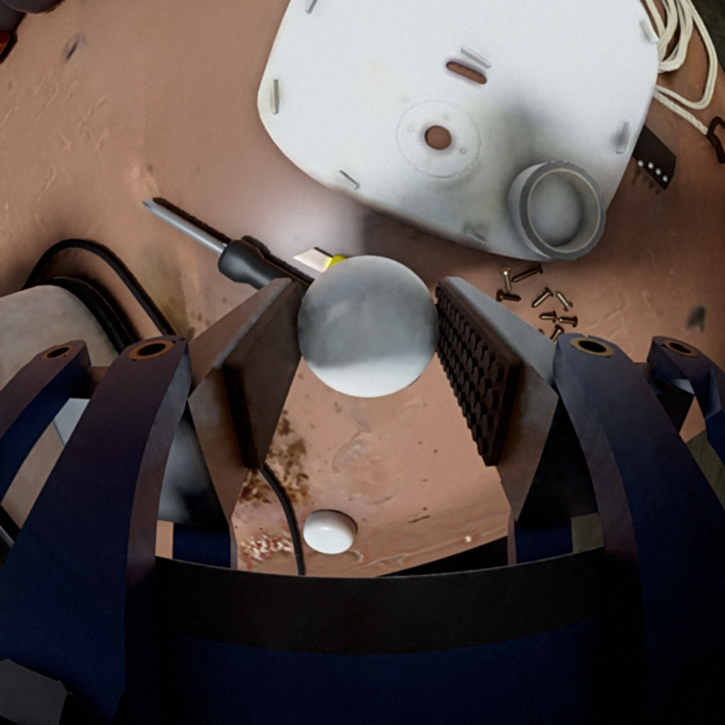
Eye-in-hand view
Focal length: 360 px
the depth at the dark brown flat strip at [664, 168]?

13.3cm

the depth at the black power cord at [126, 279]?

18.1cm

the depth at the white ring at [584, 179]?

12.5cm

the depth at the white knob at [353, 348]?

8.9cm

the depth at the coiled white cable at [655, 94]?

11.4cm

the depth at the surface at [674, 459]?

1.9cm

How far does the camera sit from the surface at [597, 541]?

121.6cm

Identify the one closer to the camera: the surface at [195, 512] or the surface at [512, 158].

The surface at [195, 512]

